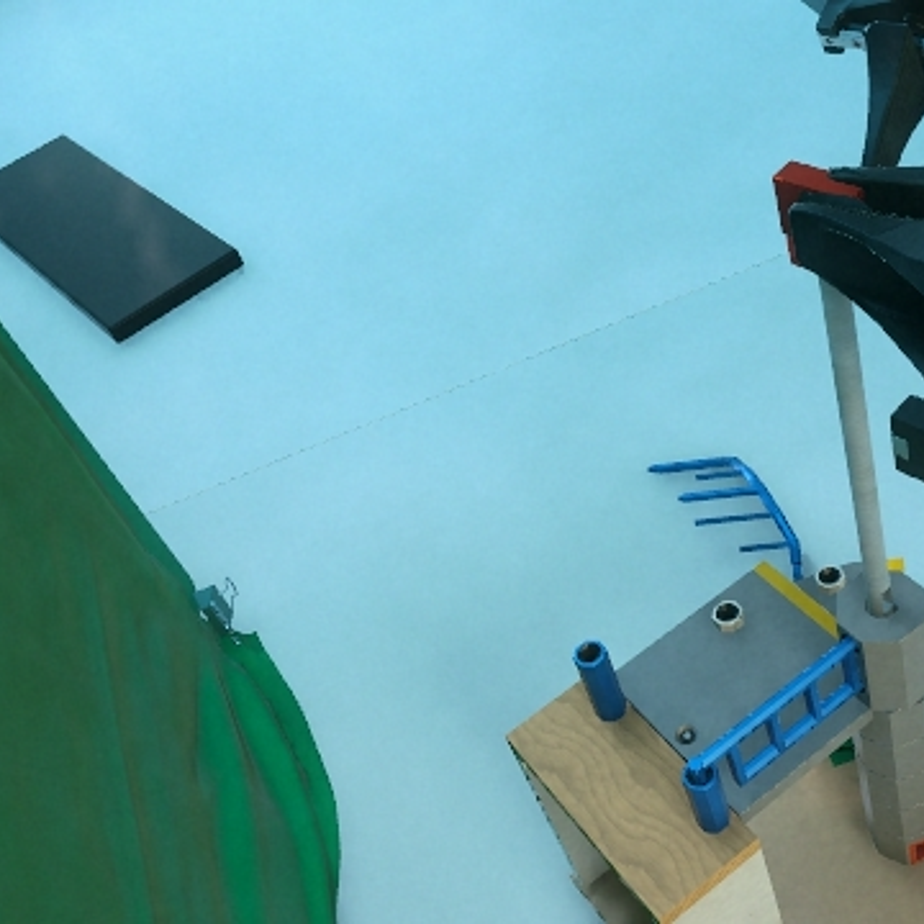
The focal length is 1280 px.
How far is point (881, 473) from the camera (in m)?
0.87
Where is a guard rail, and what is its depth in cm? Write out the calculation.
Location: (694, 768)
Endpoints: (701, 785), (857, 662)
Size in pixels = √((857 - 701)² + (785 - 662)²) = 199 px
Physical size ≈ 8.5 cm
Distance from the camera = focal length · physical size / size in pixels = 1280 · 8.5 / 199 = 54.7 cm
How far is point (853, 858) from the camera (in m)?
0.66
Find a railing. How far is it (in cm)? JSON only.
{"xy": [717, 460], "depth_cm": 89.7}
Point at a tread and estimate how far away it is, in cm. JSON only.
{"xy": [871, 755], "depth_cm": 59.2}
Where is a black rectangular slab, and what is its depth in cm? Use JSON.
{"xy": [62, 191], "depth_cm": 135.9}
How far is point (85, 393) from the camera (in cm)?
112.2
